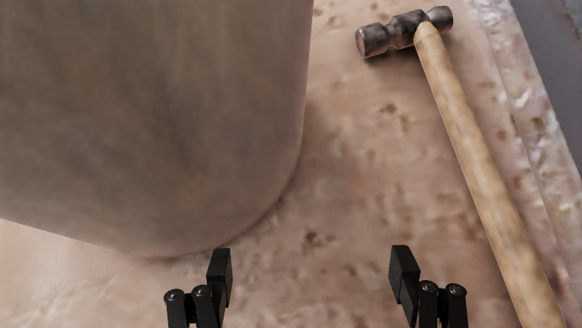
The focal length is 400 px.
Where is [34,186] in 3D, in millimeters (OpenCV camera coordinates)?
(-91, 8, 142)

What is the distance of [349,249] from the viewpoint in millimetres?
328

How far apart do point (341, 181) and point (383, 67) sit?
128mm

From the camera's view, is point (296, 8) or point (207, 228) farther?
point (207, 228)

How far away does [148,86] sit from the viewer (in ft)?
0.391

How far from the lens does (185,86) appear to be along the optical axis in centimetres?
13.0

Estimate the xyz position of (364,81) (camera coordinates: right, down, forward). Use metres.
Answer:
(0.071, -0.080, 0.389)

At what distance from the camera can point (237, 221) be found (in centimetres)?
29.9

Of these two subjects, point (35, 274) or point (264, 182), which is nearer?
point (264, 182)

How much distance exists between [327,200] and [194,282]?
0.128m

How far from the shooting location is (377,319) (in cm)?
30.7

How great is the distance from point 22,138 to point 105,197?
0.059 meters

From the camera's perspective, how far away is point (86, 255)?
1.100 ft

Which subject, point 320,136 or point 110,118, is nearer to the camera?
point 110,118

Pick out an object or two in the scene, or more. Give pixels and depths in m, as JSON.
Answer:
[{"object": "hammer", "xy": [524, 261], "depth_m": 0.291}]

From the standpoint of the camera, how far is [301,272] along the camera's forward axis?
0.323 meters

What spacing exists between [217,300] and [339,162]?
0.224 meters

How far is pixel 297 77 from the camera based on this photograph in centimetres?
21.8
